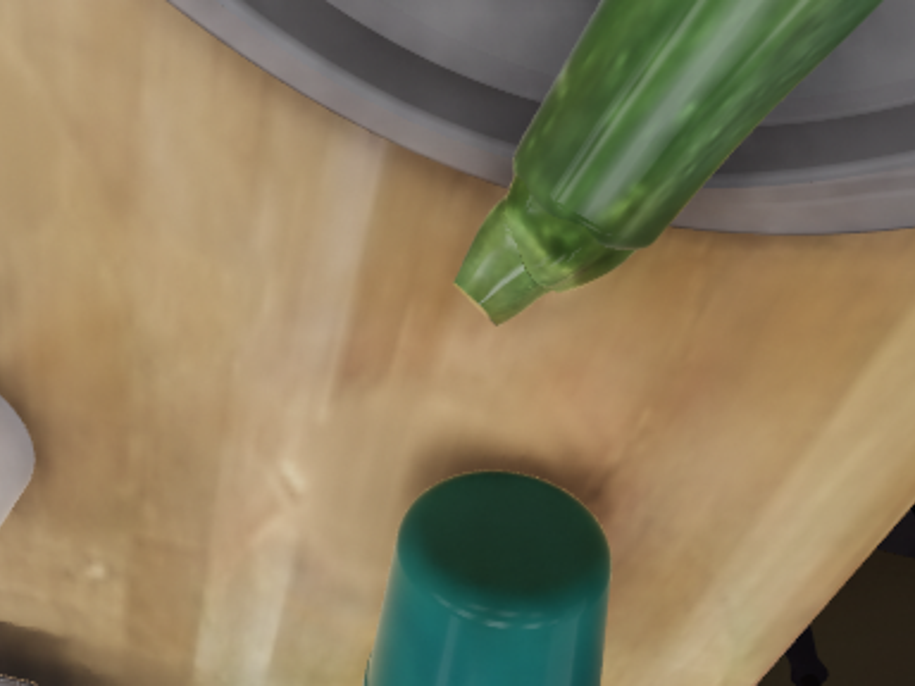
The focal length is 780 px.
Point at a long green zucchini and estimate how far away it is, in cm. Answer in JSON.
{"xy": [570, 165], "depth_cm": 13.7}
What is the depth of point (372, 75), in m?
0.160
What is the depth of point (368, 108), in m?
0.162
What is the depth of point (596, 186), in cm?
13.7
